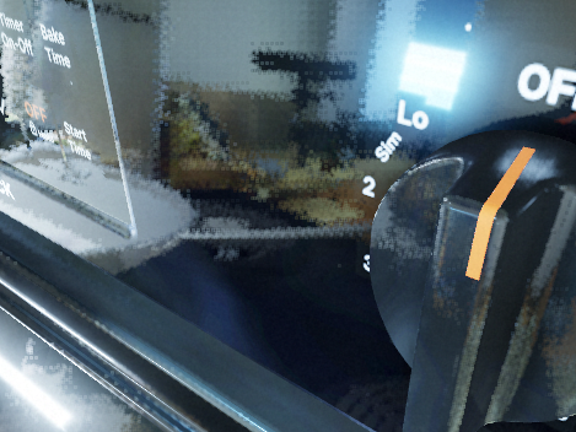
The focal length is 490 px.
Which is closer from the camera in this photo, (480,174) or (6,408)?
(480,174)

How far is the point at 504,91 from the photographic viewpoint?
0.07 m

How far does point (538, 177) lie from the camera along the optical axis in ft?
0.20

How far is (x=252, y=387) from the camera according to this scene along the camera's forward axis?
261mm

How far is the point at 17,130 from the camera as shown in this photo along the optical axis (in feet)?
0.67

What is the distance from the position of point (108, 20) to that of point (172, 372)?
0.808 ft

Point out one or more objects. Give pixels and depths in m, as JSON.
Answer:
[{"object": "start time button", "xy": [76, 128], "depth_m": 0.175}, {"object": "stove knob", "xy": [521, 220], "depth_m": 0.055}, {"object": "bake time button", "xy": [63, 50], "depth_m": 0.162}]

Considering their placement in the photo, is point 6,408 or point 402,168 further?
point 6,408

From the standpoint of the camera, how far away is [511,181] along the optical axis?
0.06 metres

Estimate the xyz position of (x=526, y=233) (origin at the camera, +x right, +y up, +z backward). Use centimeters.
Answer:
(3.1, -0.2, -5.9)

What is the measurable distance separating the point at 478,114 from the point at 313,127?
1.42 inches

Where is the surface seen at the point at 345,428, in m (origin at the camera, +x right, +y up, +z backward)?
(0.028, -0.097, -0.216)

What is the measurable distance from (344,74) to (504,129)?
0.03 meters

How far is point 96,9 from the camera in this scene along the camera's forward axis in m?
0.14

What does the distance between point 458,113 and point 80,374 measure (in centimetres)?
34.7

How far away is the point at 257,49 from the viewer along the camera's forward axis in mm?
108

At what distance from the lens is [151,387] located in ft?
1.07
